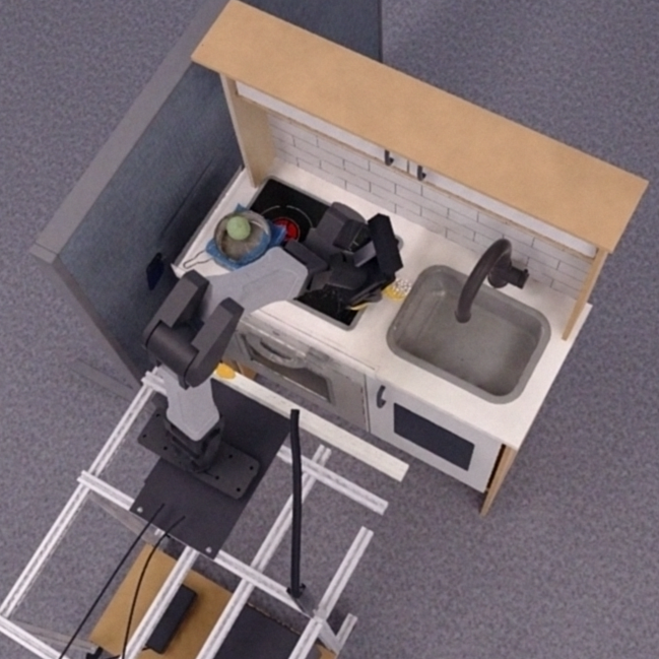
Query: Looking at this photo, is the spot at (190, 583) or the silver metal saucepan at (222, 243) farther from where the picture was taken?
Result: The more distant is the spot at (190, 583).
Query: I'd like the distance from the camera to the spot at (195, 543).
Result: Maybe 1.70 m.
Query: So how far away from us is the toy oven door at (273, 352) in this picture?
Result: That's 2.04 m.
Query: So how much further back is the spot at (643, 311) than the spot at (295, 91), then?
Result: My estimate is 0.99 m.
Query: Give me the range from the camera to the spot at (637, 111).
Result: Roughly 2.66 m from the viewpoint.
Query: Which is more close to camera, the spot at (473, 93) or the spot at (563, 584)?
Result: The spot at (563, 584), by the look of it.
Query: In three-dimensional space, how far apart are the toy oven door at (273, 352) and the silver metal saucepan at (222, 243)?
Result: 0.27 m or so.
